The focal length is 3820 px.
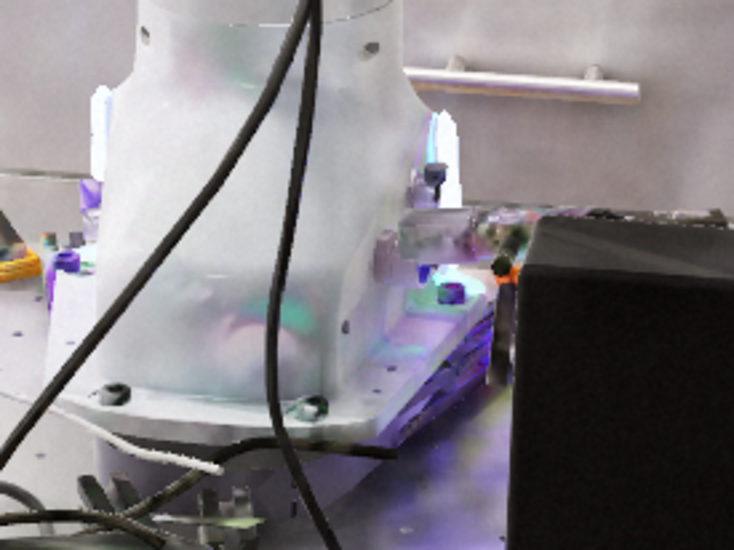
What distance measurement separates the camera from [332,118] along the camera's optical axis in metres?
1.551

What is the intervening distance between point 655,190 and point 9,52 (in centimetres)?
36.7

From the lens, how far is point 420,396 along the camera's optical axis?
5.257 feet

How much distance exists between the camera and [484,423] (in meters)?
1.620

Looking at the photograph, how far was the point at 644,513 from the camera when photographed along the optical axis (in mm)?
1421

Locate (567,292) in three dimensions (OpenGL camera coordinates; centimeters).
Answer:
(7.4, -0.6, -141.0)

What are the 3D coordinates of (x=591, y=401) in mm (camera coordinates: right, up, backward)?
(83, -47, -1416)

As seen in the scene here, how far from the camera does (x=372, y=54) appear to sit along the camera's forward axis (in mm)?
1571

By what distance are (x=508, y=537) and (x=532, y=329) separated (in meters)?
0.081

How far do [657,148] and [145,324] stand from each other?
63.0cm

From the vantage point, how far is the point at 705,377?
1408 millimetres

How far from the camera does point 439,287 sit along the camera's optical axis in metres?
1.620

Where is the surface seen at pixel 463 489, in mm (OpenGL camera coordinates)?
(39, -88, -1560)

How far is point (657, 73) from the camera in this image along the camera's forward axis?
6.811 feet

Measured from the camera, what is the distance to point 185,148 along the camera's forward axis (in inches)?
60.69
